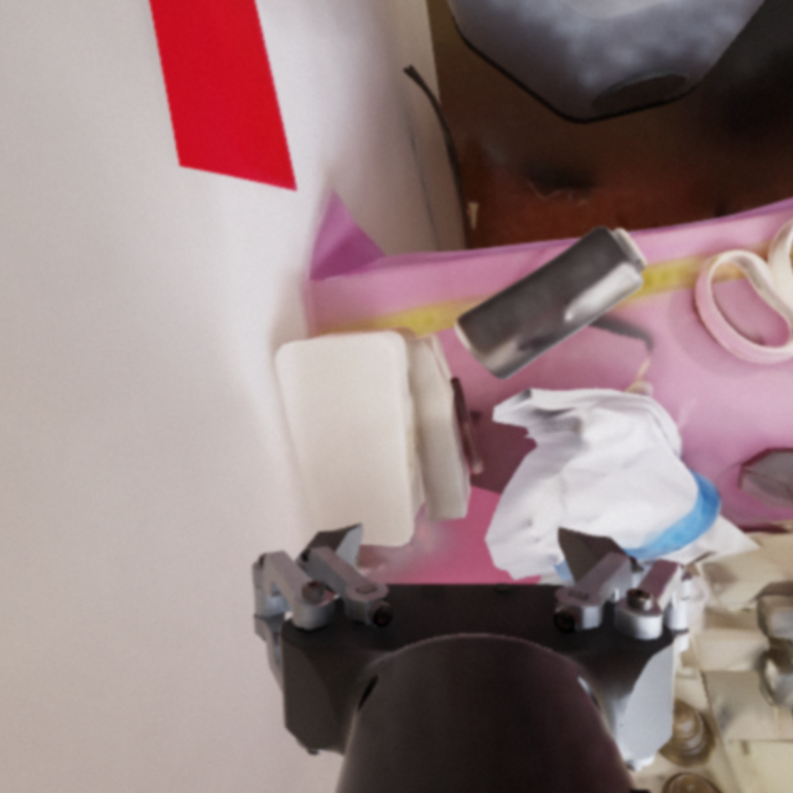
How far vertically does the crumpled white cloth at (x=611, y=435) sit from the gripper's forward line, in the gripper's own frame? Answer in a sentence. The up/down offset of the crumpled white cloth at (x=611, y=435) from the tool axis, in the tool frame, is 3.9 cm up.
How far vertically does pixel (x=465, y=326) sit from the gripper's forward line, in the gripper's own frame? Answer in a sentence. The up/down offset of pixel (x=465, y=326) from the tool axis, in the tool frame, is 10.2 cm up.
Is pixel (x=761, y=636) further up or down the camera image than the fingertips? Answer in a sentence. In the camera image, pixel (x=761, y=636) appears further down.
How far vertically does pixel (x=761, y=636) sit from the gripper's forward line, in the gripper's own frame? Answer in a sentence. The up/down offset of pixel (x=761, y=636) from the tool axis, in the tool frame, is 6.1 cm down.
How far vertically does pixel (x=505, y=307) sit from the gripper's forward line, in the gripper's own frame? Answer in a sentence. The up/down offset of pixel (x=505, y=307) from the tool axis, in the tool frame, is 11.2 cm up.
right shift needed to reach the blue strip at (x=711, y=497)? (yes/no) Yes.
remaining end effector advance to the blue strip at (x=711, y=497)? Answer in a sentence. Along the gripper's pointing direction, the blue strip at (x=711, y=497) lies ahead of the fingertips by 6.3 cm.
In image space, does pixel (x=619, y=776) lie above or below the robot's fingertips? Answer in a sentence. In the picture, pixel (x=619, y=776) is below the robot's fingertips.
